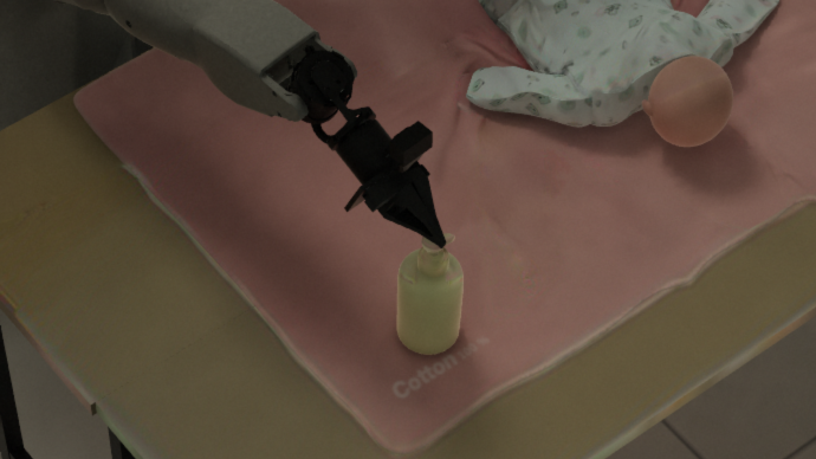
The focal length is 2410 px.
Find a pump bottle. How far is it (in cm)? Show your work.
Pixel: (426, 297)
Edge pixels: (397, 301), (462, 301)
Size in the image = 462 - 397 = 65 px
True size ≈ 7.4 cm
Depth = focal length · true size / size in the image = 2410 · 7.4 / 65 = 274.4 cm
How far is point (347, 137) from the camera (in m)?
2.65
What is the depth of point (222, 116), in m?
2.97
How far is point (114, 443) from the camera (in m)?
2.91
